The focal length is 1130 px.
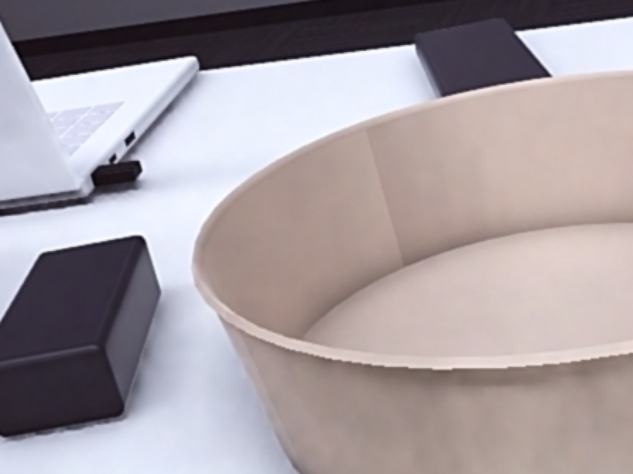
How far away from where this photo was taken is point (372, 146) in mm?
366

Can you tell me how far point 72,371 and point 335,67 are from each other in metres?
0.38

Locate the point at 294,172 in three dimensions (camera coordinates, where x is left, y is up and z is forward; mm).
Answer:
(6, 19, 349)

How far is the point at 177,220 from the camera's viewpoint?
0.48 meters

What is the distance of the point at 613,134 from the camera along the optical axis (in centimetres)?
36.6

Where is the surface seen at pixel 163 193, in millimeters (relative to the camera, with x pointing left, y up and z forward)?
(68, 19, 513)

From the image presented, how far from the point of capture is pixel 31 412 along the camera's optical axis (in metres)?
0.33

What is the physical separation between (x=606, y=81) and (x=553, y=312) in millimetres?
85

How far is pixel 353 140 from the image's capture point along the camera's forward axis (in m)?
0.36

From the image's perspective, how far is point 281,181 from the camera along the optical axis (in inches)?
13.59

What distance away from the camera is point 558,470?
0.733 feet

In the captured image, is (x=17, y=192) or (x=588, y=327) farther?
(x=17, y=192)

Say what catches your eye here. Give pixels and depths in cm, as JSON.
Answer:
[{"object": "power adapter", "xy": [93, 304], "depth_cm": 34.6}]

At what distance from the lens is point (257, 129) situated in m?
0.58

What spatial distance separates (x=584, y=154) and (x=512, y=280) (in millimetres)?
53

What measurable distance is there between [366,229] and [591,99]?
0.08m
